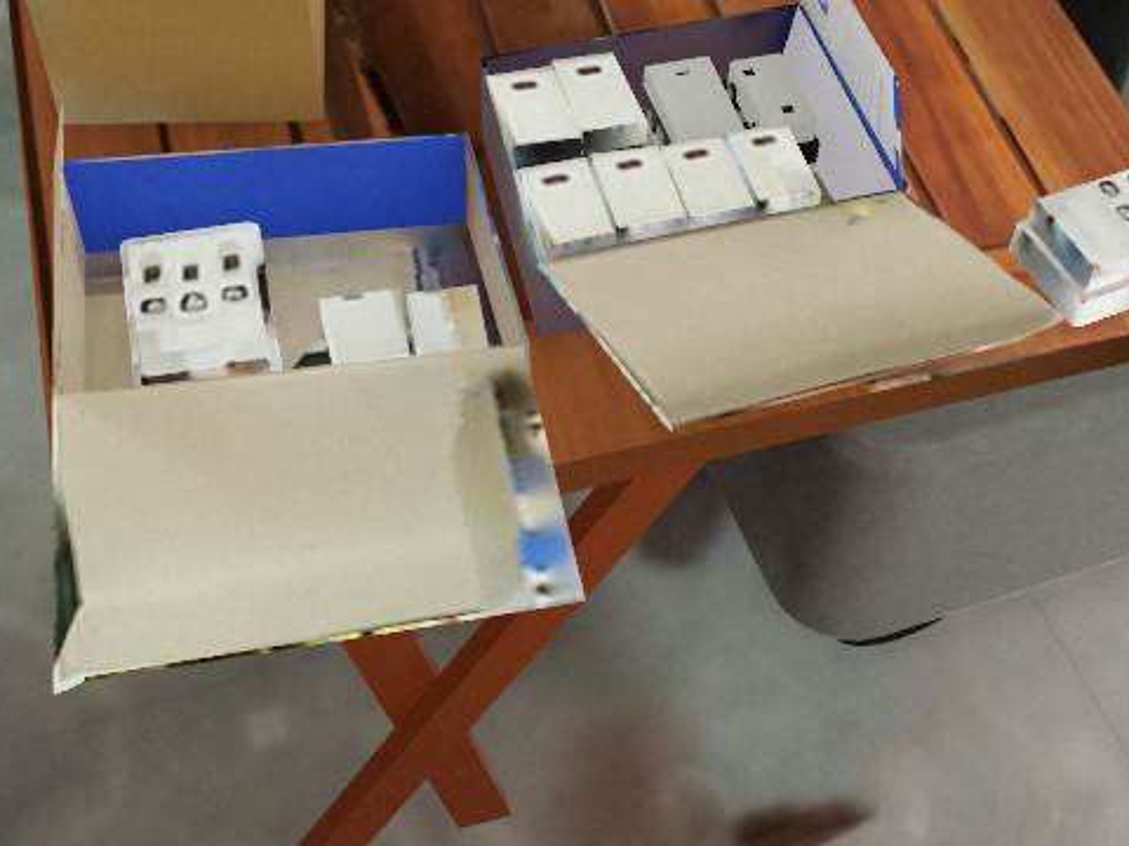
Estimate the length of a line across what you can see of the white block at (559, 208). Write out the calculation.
Physical span ≈ 2.4 cm
Edge pixels: (532, 216), (599, 197)
Apparent span = √((599 - 532)² + (216 - 197)²) = 70 px
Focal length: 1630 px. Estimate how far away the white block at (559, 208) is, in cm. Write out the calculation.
Depth = focal length · physical span / apparent span = 1630 · 2.4 / 70 = 55.9 cm
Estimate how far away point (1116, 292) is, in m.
0.587
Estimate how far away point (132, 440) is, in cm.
47.0
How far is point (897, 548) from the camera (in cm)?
100.0
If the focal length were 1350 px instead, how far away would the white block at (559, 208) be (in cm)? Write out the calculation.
Depth = focal length · physical span / apparent span = 1350 · 2.4 / 70 = 46.3 cm
